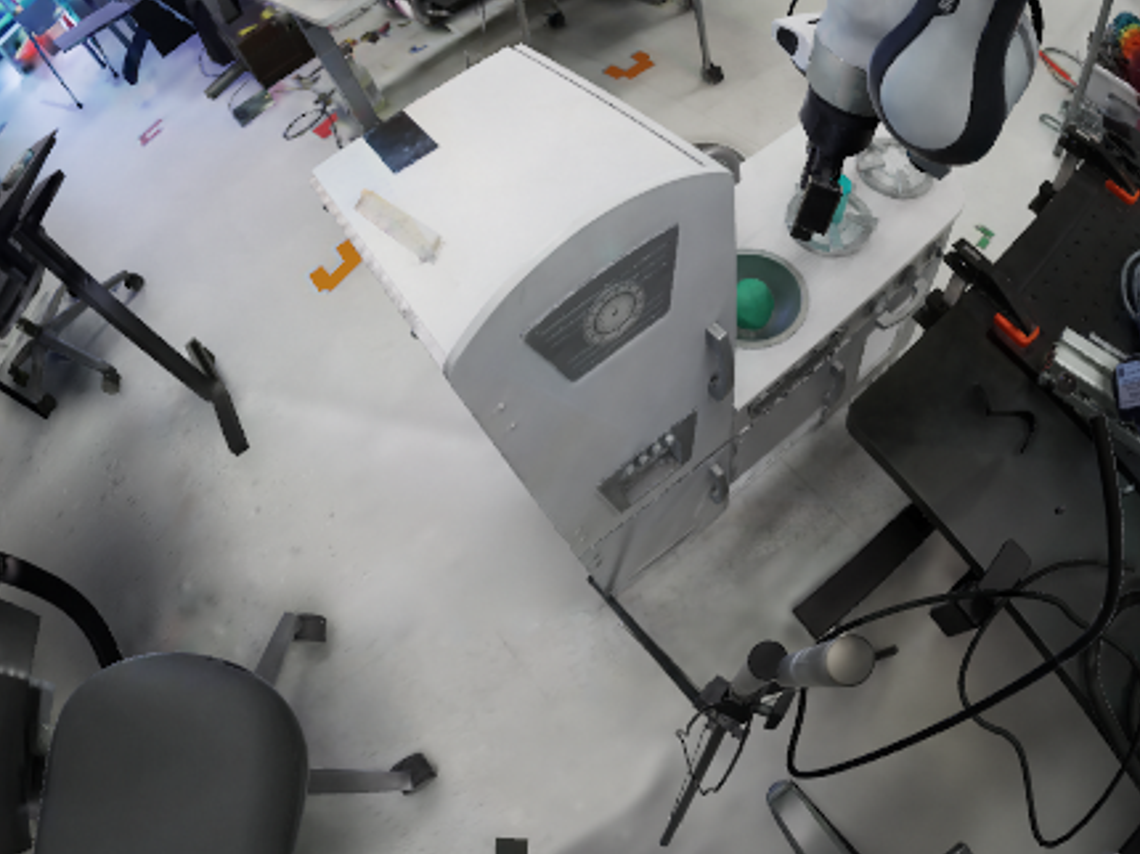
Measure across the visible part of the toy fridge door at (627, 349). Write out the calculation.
Physical size ≈ 25.4 cm
Endpoints: (496, 448), (736, 268)
Size in pixels = √((736 - 496)² + (448 - 268)²) = 300 px
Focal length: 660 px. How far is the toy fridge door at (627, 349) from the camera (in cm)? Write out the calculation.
Depth = focal length × physical size / size in pixels = 660 × 25.4 / 300 = 55.9 cm
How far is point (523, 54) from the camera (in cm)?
60.2
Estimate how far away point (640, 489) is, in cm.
78.2
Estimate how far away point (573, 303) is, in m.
0.438
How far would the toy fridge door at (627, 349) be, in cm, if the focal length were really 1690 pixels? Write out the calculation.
Depth = focal length × physical size / size in pixels = 1690 × 25.4 / 300 = 143.1 cm
